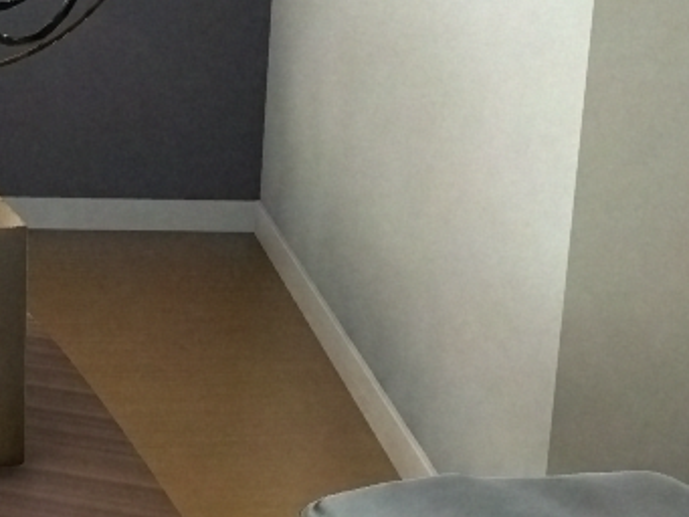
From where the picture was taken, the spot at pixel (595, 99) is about 2.49m away.
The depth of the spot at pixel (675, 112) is 2.52m.
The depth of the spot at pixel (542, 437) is 2.65m.
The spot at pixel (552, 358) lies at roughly 2.60m from the camera.
